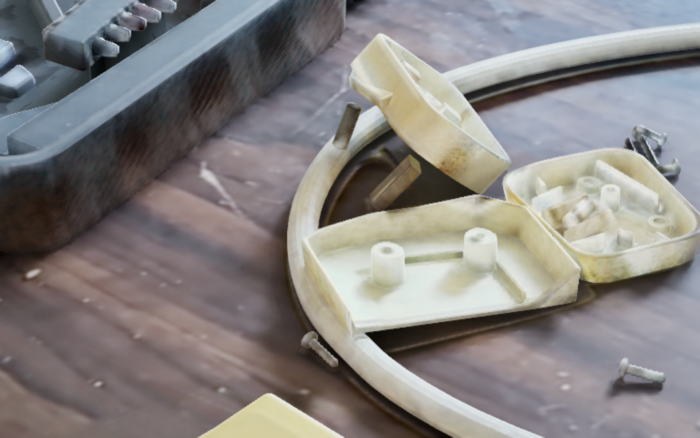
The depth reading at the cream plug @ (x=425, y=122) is 18.5 inches.
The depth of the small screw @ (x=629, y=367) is 16.7 inches.
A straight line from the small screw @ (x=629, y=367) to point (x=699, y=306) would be 1.4 inches long.
